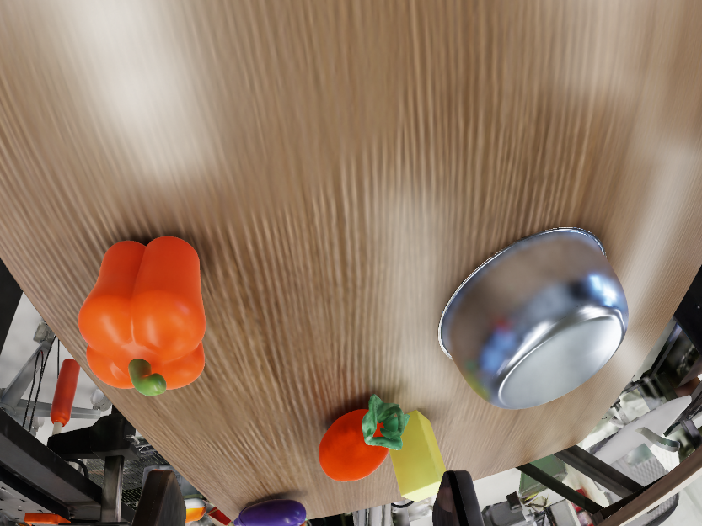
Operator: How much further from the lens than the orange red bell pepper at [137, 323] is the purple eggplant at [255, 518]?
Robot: 0.248 m
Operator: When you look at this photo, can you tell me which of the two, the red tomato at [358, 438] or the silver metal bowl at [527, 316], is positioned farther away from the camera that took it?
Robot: The red tomato
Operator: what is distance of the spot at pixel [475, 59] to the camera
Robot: 0.150 m
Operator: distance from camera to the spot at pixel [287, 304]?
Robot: 0.215 m
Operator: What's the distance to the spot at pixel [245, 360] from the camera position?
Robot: 0.238 m
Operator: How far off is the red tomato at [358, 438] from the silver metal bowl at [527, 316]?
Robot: 0.133 m
